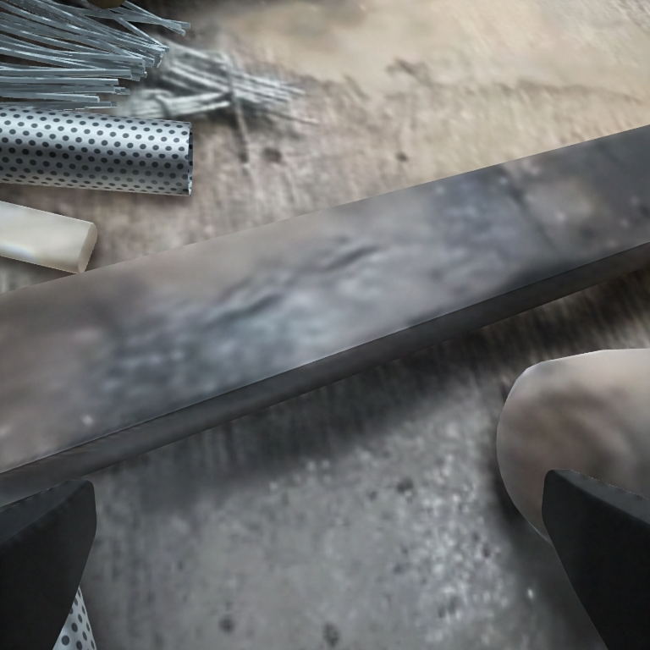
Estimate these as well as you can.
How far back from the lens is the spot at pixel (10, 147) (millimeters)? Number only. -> 243
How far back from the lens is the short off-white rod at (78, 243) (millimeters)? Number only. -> 247
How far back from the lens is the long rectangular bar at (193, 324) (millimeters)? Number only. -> 210
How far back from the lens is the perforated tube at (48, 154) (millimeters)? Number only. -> 246
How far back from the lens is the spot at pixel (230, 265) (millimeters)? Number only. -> 222
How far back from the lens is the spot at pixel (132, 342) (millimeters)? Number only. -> 204
